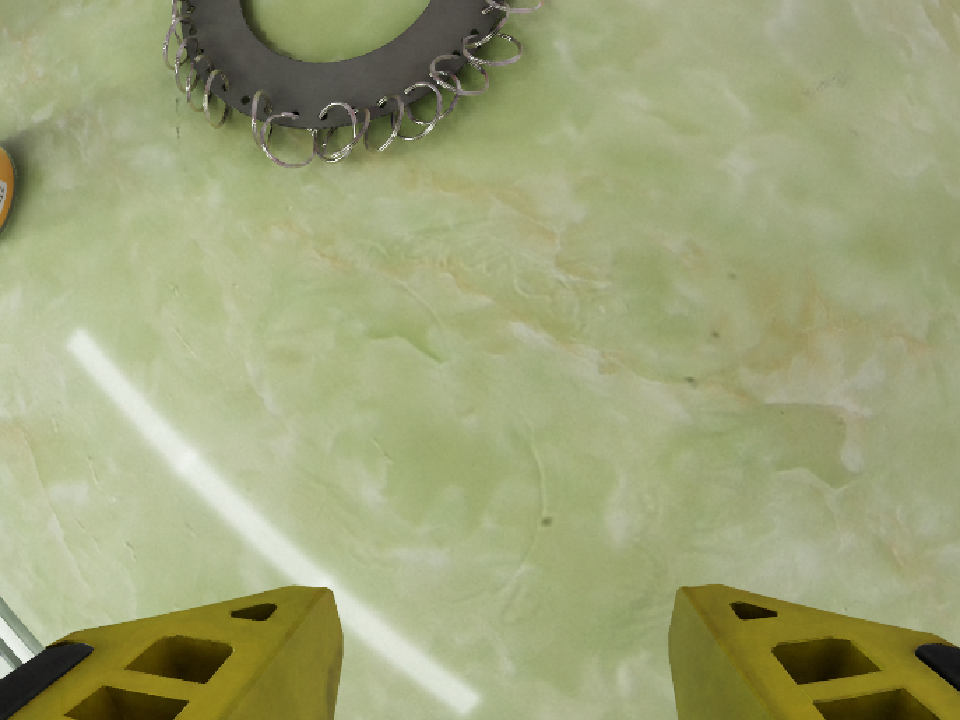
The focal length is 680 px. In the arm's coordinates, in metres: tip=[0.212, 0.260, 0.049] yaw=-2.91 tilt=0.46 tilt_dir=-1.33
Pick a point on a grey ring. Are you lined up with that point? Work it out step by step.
Grey ring: pixel (431, 32)
Where the gripper would land: (513, 470)
Error right in the image ≈ -0.032 m
Error up in the image ≈ 0.163 m
Image right, in the arm's axes = (cos(yaw), sin(yaw)) = (cos(-2.91), sin(-2.91)) = (-0.973, -0.230)
Image up, in the arm's axes = (-sin(yaw), cos(yaw)) = (0.230, -0.973)
Move = error right × image right + error up × image up = -0.032 × (-0.973, -0.230) + 0.163 × (0.230, -0.973) = (0.069, -0.151) m
Target = tip + move = (0.212, 0.260) + (0.069, -0.151) = (0.281, 0.109) m
Length of the move = √(0.069² + (-0.151)²) = 0.166 m
Lined up (within 0.02 m)? 0.166 ≥ 0.02, so no
